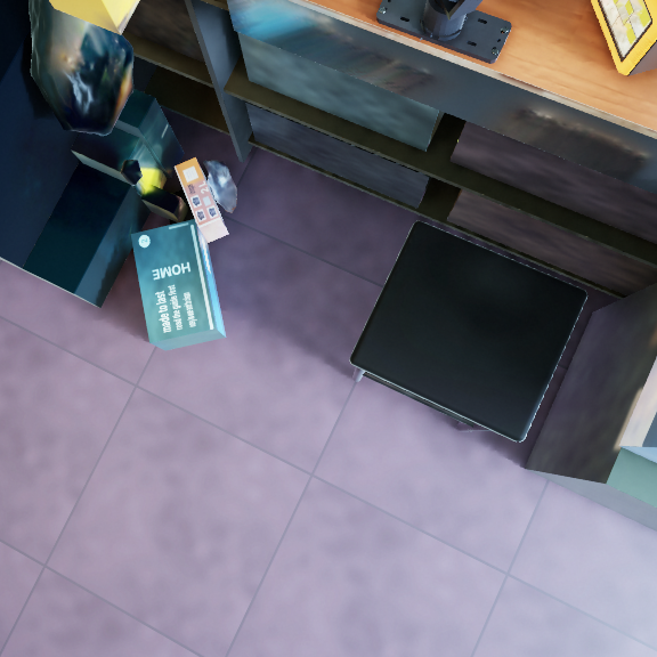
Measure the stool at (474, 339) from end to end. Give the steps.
Real size ≈ 38.6 cm
Edge pixels: (378, 297), (553, 374)
Apparent size = √((553 - 378)² + (374 - 297)²) = 191 px
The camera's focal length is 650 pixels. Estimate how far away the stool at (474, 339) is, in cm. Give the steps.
Depth = focal length × real size / apparent size = 650 × 38.6 / 191 = 131.4 cm
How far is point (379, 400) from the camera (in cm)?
192.2
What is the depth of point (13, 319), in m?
2.092
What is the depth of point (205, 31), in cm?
142.3
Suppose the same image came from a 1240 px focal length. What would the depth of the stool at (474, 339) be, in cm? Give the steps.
Depth = focal length × real size / apparent size = 1240 × 38.6 / 191 = 250.6 cm
